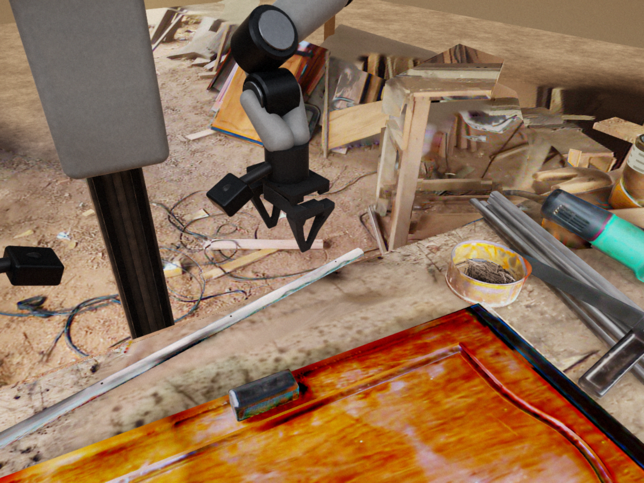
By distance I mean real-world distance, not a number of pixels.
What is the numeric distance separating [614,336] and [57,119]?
0.848m

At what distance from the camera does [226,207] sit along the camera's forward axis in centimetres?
55.6

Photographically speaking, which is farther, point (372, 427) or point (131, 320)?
point (131, 320)

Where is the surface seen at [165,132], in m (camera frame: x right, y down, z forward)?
(-0.263, -0.182, 0.800)

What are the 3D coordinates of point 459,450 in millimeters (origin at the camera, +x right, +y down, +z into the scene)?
(141, 214, 491)

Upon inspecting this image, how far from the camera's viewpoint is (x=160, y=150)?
2.634 feet

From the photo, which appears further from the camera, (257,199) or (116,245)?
(116,245)

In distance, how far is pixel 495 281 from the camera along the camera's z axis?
2.469 ft

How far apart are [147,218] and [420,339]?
630 mm

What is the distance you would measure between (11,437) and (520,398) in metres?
0.562

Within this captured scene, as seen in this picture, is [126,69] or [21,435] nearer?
[21,435]

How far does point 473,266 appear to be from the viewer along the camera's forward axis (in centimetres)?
78.0

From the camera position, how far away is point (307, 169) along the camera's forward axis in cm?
61.4

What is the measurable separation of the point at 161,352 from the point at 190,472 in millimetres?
187

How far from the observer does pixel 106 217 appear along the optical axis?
3.067ft

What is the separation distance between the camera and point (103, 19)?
2.184 feet

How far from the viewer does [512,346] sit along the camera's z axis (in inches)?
24.00
